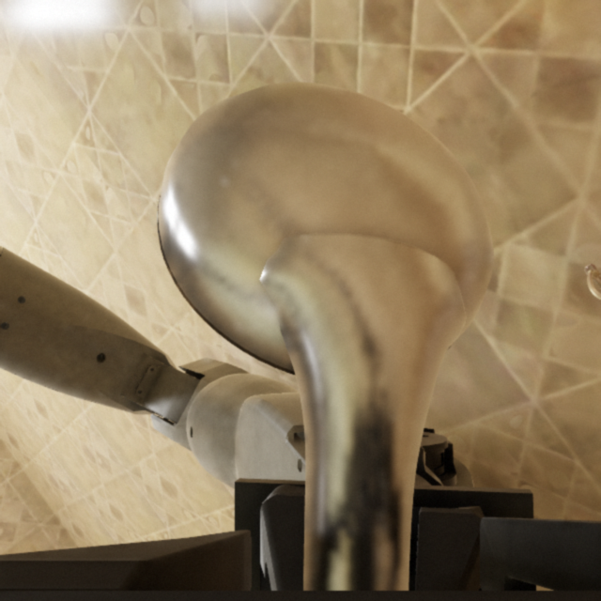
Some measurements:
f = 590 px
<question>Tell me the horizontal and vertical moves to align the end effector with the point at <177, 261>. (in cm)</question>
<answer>left 4.4 and up 6.2</answer>
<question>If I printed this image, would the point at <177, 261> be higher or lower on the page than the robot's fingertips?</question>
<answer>higher</answer>
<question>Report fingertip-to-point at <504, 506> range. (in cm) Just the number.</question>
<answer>9.2</answer>
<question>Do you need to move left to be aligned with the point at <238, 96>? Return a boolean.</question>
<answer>true</answer>
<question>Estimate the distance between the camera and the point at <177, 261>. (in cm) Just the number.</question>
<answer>14.3</answer>
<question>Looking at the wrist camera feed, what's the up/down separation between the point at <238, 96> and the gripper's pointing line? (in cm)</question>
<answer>up 10.8</answer>
